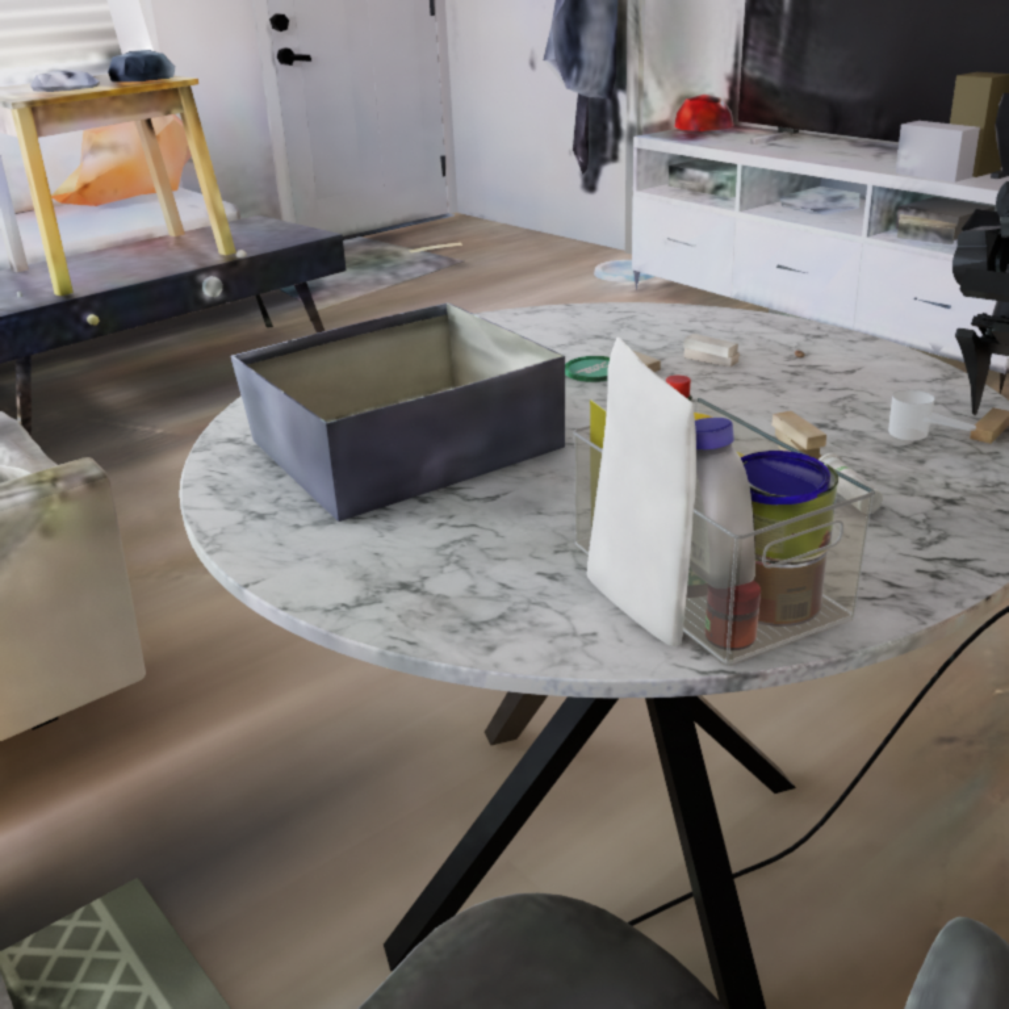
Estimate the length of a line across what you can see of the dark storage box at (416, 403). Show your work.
True span ≈ 38.1 cm
Endpoints: (259, 445), (564, 365)
Span in pixels = √((564 − 259)² + (445 − 365)²) = 315 px
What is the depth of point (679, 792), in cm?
146.2
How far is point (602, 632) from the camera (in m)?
0.964
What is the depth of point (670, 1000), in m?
0.946
